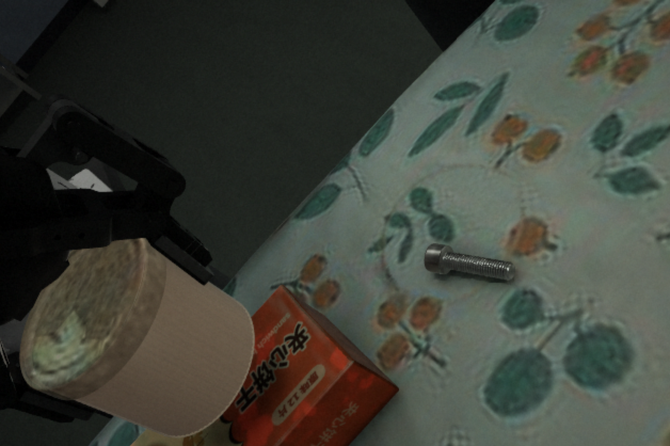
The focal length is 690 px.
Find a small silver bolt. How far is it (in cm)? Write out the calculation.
Location: (441, 260)
Edge pixels: (424, 255), (514, 273)
Size in the image = √((514 − 424)² + (273 − 255)²) = 92 px
Actual size ≈ 5.1 cm
Distance = focal length × actual size / size in the image = 690 × 5.1 / 92 = 38.2 cm
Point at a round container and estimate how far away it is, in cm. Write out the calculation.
Location: (165, 383)
Edge pixels: (138, 425), (223, 291)
Size in the image = √((223 − 138)² + (425 − 291)²) = 159 px
Actual size ≈ 7.3 cm
Distance = focal length × actual size / size in the image = 690 × 7.3 / 159 = 31.7 cm
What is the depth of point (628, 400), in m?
0.299
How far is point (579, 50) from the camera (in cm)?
42.0
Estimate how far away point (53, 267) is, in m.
0.279
